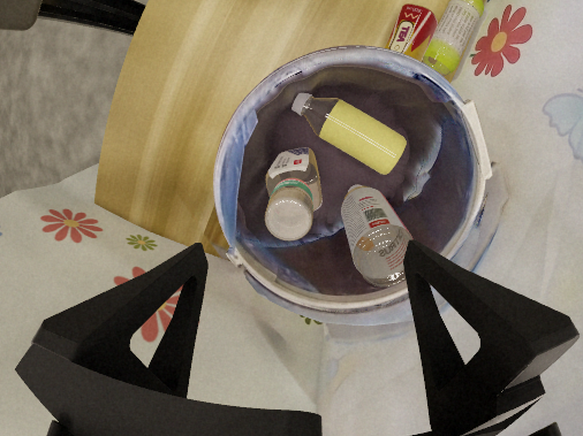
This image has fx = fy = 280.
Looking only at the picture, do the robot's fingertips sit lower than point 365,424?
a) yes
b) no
b
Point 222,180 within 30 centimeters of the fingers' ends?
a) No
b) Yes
b
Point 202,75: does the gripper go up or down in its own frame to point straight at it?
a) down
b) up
b
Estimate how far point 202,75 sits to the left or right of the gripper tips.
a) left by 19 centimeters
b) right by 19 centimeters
a
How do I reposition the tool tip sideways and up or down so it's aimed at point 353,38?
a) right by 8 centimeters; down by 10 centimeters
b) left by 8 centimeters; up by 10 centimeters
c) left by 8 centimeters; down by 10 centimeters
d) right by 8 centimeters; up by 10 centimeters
d
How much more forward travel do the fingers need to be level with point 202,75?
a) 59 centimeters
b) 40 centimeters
b
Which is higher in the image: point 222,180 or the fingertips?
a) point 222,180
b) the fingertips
a
